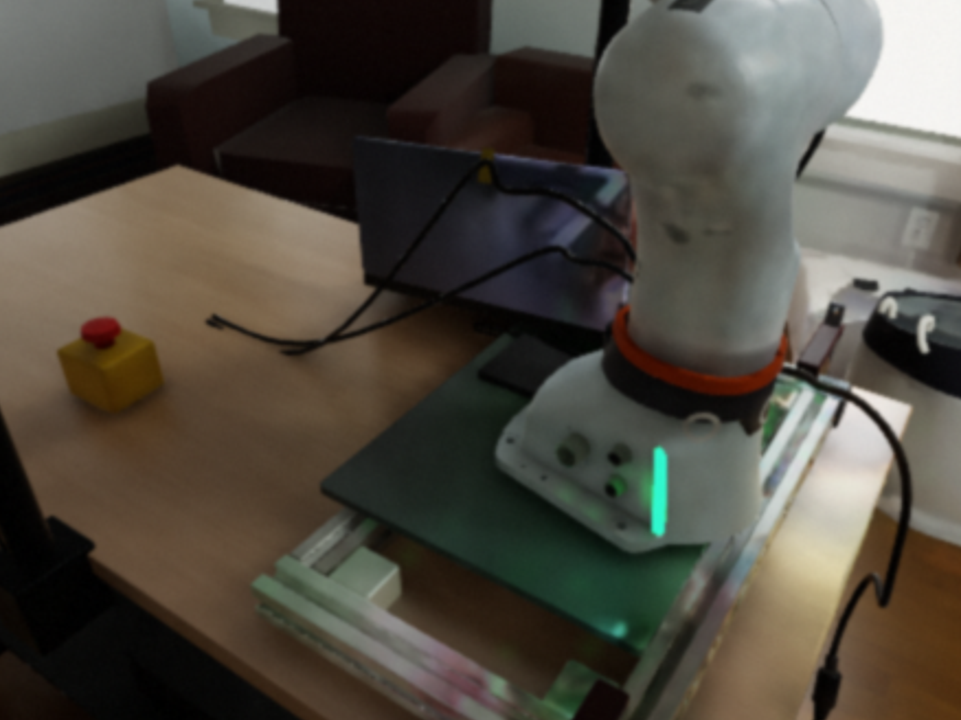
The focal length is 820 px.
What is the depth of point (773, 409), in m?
0.794
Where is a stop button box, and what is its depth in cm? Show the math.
Location: (117, 354)
Edges: (68, 384), (153, 341)
Apparent span = sqrt((153 - 68)**2 + (384 - 341)**2) = 95 px
Real span ~ 9.7 cm
Depth = focal length * real span / apparent span = 820 * 9.7 / 95 = 83.7 cm
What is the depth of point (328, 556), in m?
0.640
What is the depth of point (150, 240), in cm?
116.5
